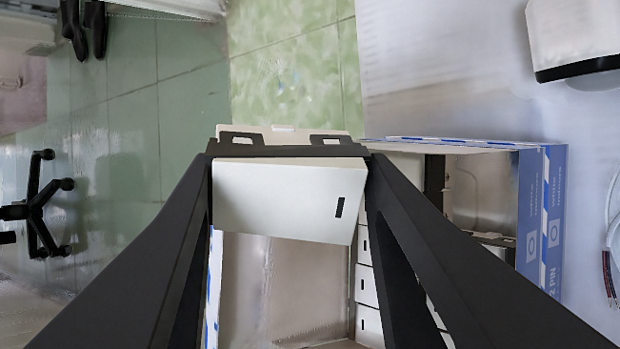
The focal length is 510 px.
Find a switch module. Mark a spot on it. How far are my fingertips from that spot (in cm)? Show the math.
Where the fingertips would meet: at (288, 168), depth ≈ 13.7 cm
Switch module: at (311, 166), depth ≈ 12.1 cm
Ahead = object depth − fingertip depth = 12.1 − 13.7 = -1.6 cm
Right of the fingertips ≈ 0.4 cm
Down from the fingertips ≈ -0.2 cm
Distance = √(ahead² + right² + down²) = √((-1.6)² + 0.4² + (-0.2)²) = 1.7 cm
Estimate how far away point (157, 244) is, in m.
0.093
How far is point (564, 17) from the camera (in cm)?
23.1
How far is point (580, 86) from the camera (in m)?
0.239
